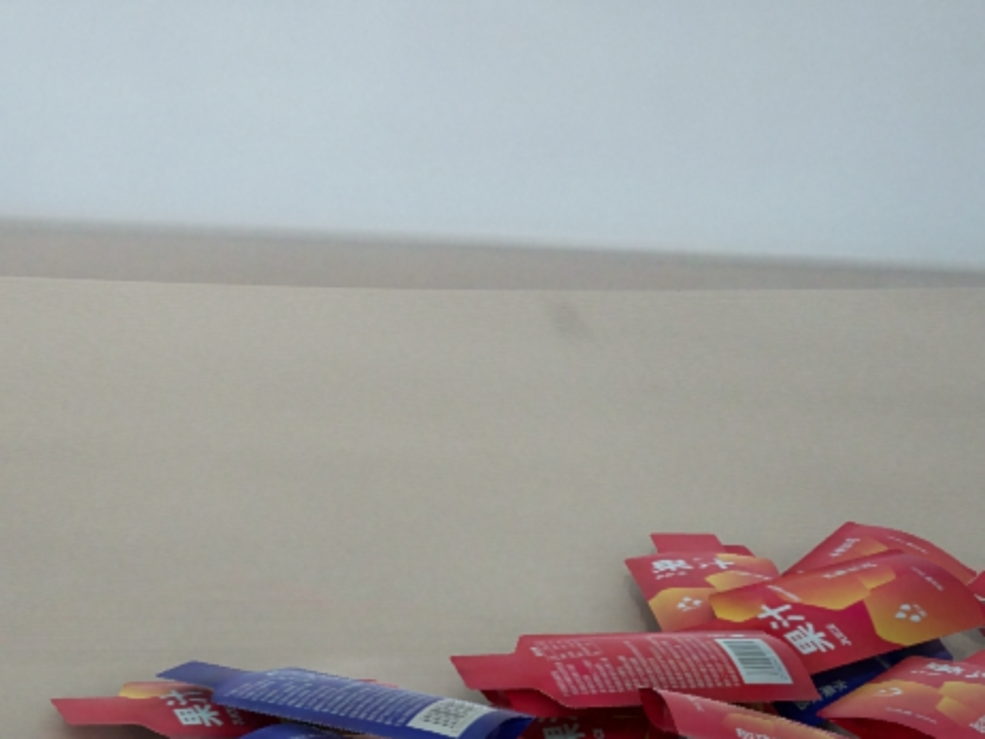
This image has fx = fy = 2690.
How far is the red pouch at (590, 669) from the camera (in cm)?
104.8
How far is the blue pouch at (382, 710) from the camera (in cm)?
102.9
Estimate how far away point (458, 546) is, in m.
1.205
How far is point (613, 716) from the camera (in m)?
1.037
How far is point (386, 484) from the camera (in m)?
1.260
